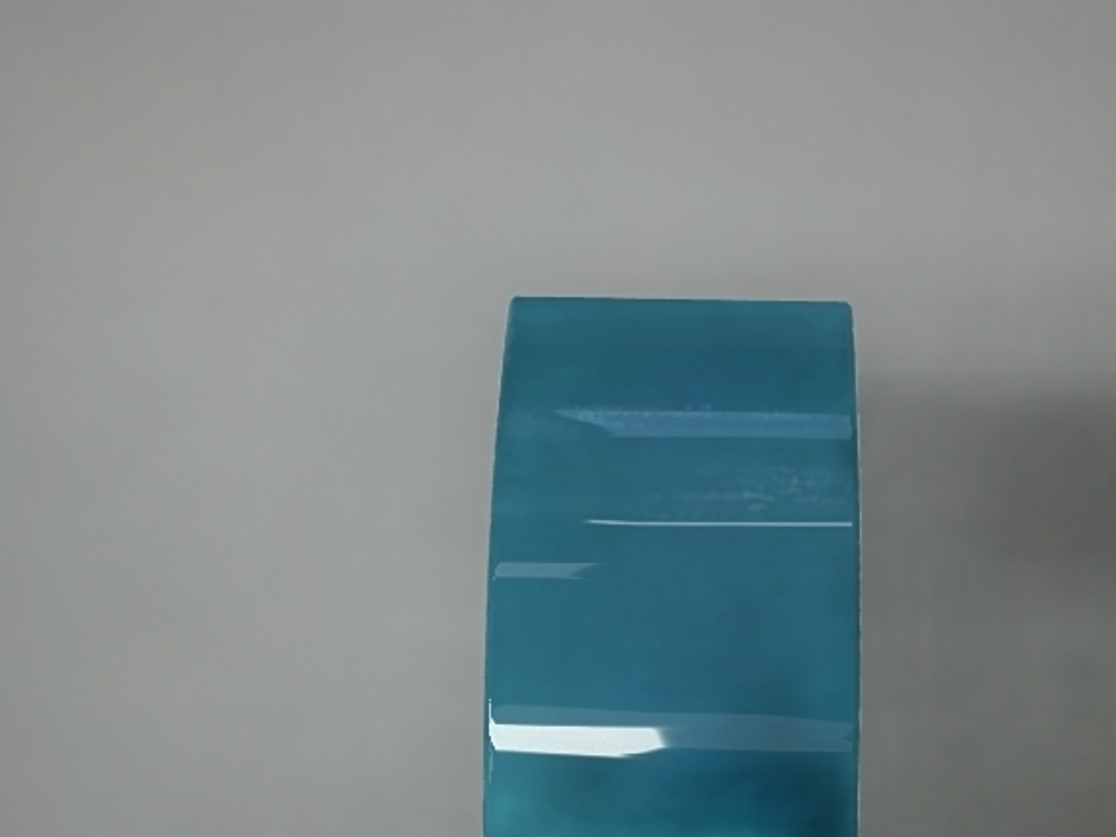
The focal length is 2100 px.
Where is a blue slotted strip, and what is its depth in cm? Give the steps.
Location: (668, 606)
Endpoints: (483, 742), (859, 742)
Size in the image = 859 - 483 = 376 px
Actual size ≈ 2.2 cm
Distance = focal length · actual size / size in the image = 2100 · 2.2 / 376 = 12.3 cm
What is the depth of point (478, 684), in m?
0.218
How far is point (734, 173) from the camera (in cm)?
20.1
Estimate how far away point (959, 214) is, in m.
0.205
